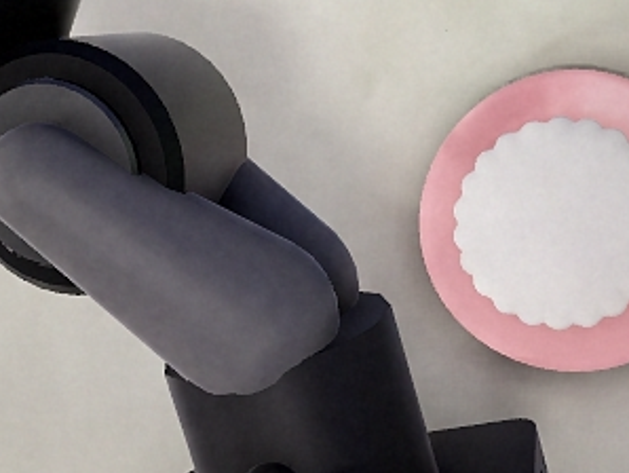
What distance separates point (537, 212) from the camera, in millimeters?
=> ~275 mm
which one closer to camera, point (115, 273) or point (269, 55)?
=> Point (115, 273)
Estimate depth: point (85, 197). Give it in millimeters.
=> ~184 mm
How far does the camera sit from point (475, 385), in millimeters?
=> ~304 mm
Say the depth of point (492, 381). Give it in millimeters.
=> ~302 mm
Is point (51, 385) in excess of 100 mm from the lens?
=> Yes
